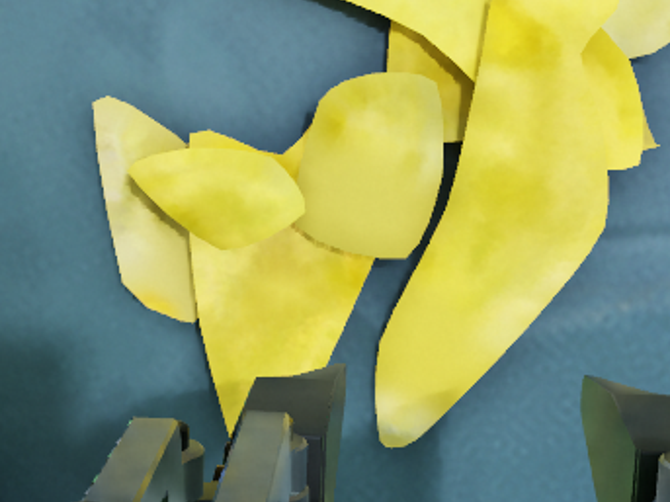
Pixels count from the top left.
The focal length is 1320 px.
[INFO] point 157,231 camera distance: 30 cm
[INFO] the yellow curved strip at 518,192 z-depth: 28 cm
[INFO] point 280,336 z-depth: 30 cm
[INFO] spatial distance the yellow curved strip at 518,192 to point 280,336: 6 cm
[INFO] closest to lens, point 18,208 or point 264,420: point 264,420
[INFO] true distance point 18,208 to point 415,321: 9 cm
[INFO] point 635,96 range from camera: 28 cm
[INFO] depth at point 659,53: 29 cm
